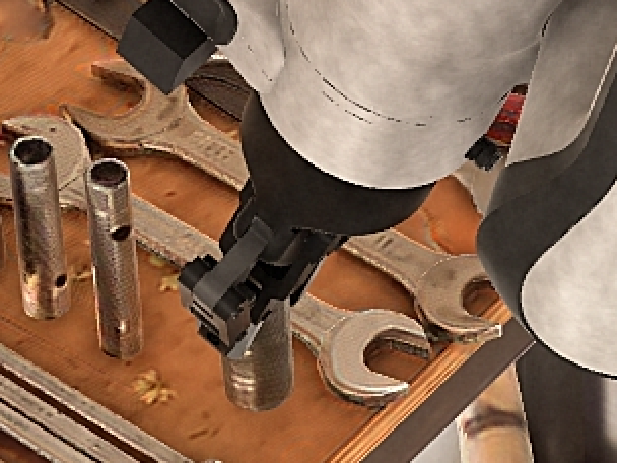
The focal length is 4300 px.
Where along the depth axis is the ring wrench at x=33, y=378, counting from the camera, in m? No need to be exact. 1.7 metres
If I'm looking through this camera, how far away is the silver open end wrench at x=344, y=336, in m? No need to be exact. 1.7 metres
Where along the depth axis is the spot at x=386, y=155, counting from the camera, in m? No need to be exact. 1.5 metres
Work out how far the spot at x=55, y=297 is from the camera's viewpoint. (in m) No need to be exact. 1.8 metres
